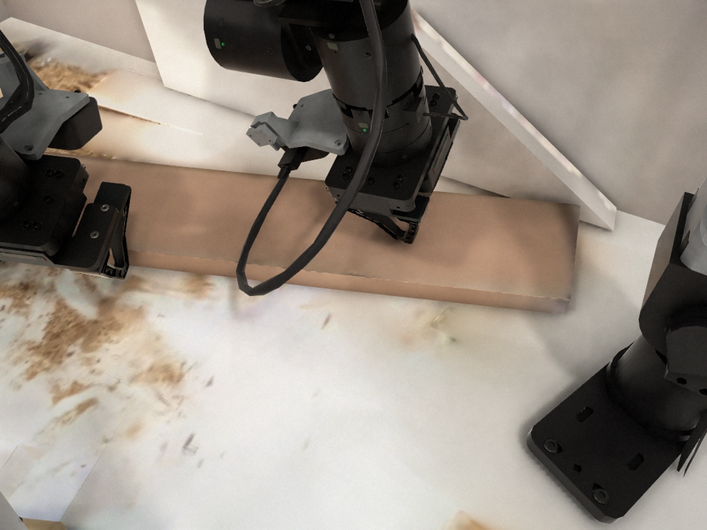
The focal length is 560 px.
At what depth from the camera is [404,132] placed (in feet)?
1.160

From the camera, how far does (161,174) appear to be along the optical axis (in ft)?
1.620

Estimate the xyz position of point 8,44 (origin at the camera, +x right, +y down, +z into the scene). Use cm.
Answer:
(-20.2, -12.9, 32.8)

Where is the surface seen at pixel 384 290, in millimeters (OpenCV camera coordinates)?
(25, 20, 447)

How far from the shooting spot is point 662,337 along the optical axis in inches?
12.41

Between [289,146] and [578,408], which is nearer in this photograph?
[578,408]

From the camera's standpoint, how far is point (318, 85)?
0.539m

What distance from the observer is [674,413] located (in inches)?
13.81

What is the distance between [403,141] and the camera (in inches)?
14.15

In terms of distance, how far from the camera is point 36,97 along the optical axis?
0.383 metres

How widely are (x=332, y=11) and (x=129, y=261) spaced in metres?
0.256

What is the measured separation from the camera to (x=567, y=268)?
1.519 ft

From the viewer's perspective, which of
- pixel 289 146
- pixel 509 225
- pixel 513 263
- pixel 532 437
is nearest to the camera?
pixel 532 437

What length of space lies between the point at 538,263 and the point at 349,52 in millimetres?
253

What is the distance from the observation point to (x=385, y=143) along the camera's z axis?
35.7 centimetres

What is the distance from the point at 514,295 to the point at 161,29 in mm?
432

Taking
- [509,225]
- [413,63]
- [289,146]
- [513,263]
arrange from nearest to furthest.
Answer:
[413,63], [289,146], [513,263], [509,225]

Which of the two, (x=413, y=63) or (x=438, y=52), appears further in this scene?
(x=438, y=52)

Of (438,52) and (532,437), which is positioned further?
(438,52)

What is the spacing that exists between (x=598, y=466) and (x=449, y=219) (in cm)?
22.7

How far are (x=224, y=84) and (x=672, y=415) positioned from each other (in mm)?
496

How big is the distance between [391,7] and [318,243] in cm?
13.7

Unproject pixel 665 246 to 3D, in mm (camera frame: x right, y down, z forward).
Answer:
(175, -11, 313)
